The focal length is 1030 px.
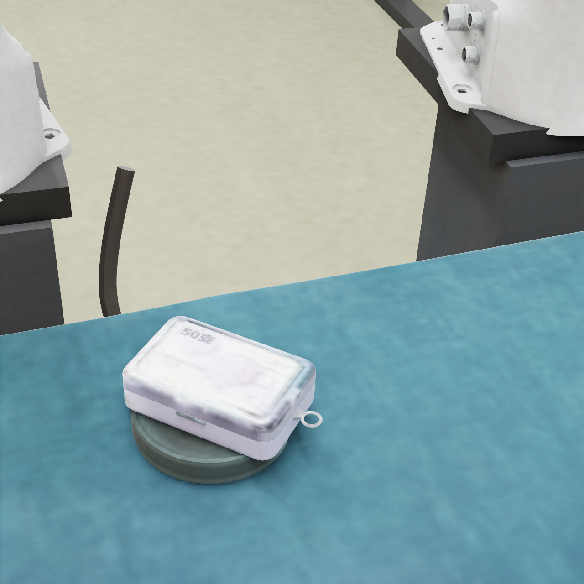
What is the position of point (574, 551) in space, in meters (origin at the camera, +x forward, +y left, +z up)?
(0.520, -0.143, -0.131)

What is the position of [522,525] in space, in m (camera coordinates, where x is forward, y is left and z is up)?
(0.531, -0.119, -0.121)

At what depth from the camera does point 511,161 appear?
32.51 inches

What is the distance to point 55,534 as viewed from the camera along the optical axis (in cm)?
51.5

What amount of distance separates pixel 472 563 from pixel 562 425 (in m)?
0.118

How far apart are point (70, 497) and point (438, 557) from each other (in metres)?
0.191

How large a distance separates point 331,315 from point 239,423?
0.506 feet

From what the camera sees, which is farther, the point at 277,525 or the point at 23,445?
the point at 23,445

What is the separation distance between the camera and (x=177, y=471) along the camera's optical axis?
1.778 ft

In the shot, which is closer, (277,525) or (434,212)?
(277,525)

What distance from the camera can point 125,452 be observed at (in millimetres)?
560

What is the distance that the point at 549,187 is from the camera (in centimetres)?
84.3

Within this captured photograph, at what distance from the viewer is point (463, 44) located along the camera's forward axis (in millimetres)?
893

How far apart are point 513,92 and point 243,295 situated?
0.303 m

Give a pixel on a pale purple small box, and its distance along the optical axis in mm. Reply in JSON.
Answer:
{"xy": [264, 395], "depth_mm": 538}

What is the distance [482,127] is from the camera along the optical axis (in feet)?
2.697

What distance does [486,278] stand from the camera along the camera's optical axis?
698 mm
